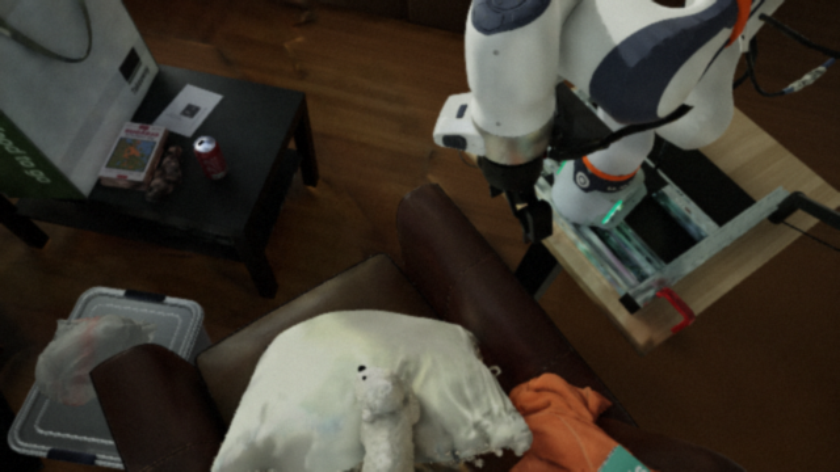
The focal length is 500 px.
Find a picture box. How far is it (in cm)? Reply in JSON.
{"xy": [131, 151], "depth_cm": 141.1}
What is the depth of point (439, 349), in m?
0.902
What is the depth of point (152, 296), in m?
1.430
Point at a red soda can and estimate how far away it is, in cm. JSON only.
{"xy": [215, 165], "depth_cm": 138.2}
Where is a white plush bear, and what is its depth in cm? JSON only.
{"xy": [390, 454], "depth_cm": 68.9}
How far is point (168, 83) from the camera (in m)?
1.616
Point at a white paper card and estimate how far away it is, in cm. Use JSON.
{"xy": [183, 117], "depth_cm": 154.4}
